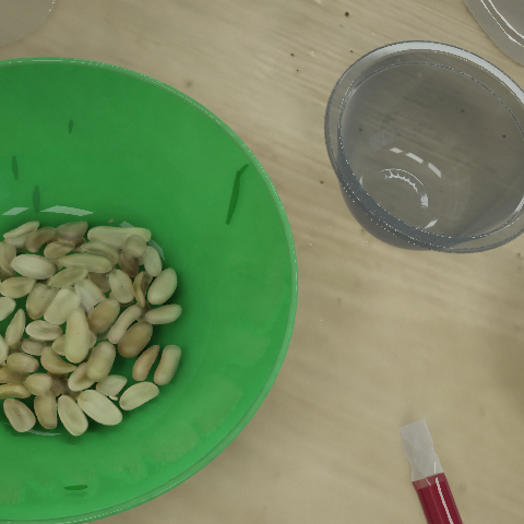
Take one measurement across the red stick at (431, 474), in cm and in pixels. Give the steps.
Real span ≈ 1.4 cm
Endpoints: (411, 482), (443, 470)
Apparent span = √((443 - 411)² + (482 - 470)²) = 34 px
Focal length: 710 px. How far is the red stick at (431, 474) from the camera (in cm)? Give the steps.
Distance = focal length · real span / apparent span = 710 · 1.4 / 34 = 29.2 cm
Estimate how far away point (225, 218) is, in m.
0.273
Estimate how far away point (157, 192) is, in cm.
28.8
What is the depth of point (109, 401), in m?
0.264
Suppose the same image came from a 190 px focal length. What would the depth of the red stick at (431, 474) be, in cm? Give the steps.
Distance = focal length · real span / apparent span = 190 · 1.4 / 34 = 7.8 cm
